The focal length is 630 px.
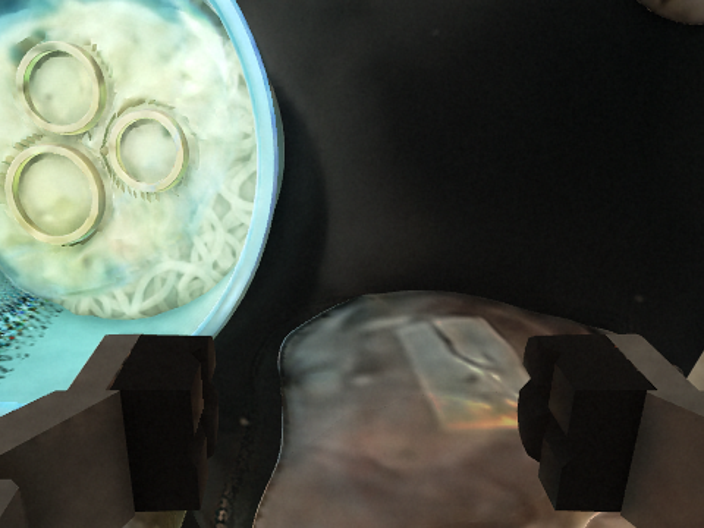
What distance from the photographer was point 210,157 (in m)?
0.25

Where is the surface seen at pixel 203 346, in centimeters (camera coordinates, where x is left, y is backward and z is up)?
(2.0, -8.3, -1.1)

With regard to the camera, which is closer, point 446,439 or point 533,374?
point 533,374

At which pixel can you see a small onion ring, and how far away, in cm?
(172, 125), 24.6 cm

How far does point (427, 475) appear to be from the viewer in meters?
0.18

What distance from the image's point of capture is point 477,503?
16.1 centimetres

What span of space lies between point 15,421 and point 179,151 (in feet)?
0.64

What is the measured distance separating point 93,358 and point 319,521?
0.378 ft

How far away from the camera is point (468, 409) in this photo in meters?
0.20

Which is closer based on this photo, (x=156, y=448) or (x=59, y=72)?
(x=156, y=448)

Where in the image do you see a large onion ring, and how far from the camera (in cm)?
(72, 154), 24.9 cm

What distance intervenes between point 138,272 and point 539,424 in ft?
0.69

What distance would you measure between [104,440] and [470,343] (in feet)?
0.57

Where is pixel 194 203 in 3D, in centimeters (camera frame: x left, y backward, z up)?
(6.4, -25.4, 2.5)

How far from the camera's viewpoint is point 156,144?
25.3 cm

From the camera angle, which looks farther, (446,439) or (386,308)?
(386,308)

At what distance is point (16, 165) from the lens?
25.1 centimetres

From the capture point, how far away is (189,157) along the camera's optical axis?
0.833 feet

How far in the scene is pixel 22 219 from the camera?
255 millimetres
